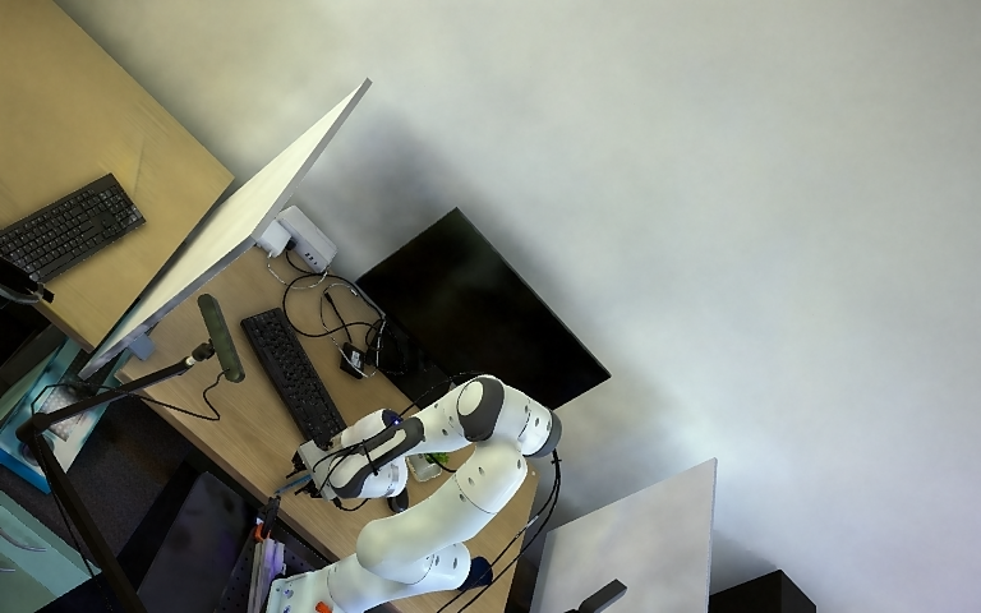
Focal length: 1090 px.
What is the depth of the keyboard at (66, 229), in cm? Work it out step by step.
Real size ≈ 14.0 cm
Opposite edges: (51, 203), (85, 259)
Size in the image = √((85 - 51)² + (259 - 203)²) = 66 px
Depth = focal length · real size / size in the image = 1090 · 14.0 / 66 = 231.2 cm
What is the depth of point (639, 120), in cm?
260.8
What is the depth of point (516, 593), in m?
3.51
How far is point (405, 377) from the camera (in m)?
3.00
